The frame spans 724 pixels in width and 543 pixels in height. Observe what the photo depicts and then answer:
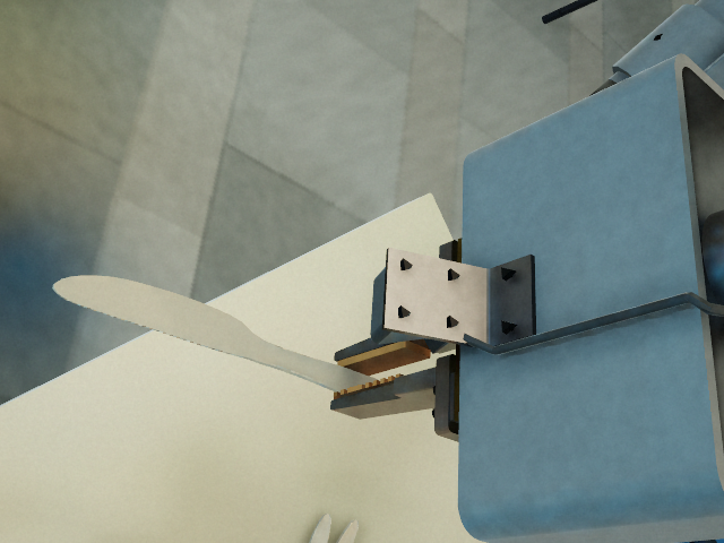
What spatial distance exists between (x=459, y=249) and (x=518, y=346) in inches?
2.33

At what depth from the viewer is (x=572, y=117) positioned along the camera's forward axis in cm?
29.5

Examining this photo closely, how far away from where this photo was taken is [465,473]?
277 mm

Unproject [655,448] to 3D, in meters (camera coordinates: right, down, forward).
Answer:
(0.074, 0.045, 0.234)

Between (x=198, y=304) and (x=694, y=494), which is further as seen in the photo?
(x=198, y=304)

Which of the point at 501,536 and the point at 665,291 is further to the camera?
the point at 501,536

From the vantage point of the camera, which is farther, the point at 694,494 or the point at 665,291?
the point at 665,291

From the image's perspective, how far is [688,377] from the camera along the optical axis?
234mm

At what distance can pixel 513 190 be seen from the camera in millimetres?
304

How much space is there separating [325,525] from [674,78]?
35.7cm

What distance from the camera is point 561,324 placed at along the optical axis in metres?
0.270

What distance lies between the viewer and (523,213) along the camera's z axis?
297mm

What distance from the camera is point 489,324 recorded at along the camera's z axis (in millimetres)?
288

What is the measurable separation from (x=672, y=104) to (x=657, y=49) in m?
0.195

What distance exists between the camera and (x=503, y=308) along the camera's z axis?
0.286 meters

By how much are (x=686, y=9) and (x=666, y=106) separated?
0.211 metres

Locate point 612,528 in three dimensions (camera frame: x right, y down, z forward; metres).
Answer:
(0.067, 0.069, 0.248)
